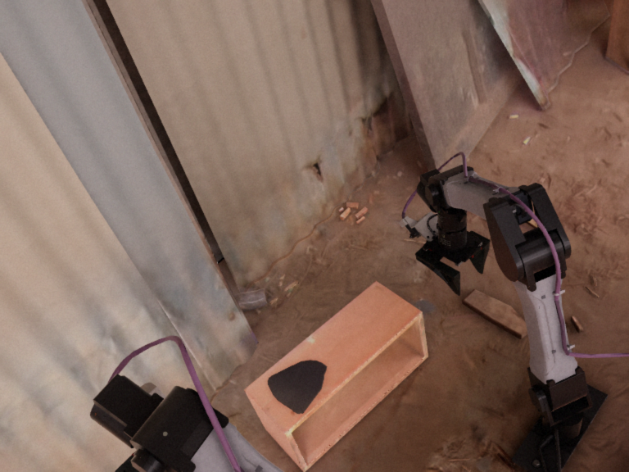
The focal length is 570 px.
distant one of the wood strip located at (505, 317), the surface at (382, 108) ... The surface at (382, 108)
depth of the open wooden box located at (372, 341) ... 107 centimeters
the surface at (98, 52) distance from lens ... 84 centimeters
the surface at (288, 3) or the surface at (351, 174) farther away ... The surface at (351, 174)
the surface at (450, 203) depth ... 103 centimeters
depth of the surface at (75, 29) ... 80 centimeters
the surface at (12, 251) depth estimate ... 84 centimeters
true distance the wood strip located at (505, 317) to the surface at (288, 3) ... 83 centimeters
